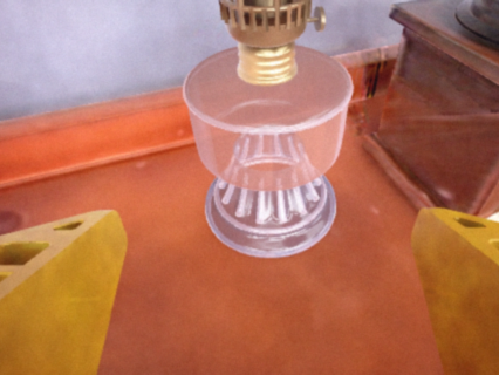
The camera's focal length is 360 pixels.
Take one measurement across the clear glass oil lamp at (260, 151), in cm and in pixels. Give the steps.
True size ≈ 5.7 cm
Edges: (199, 154), (339, 149)
Apparent size = √((339 − 199)² + (154 − 149)²) = 140 px
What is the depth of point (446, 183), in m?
0.177
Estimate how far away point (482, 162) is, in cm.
15.4
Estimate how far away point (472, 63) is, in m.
0.137
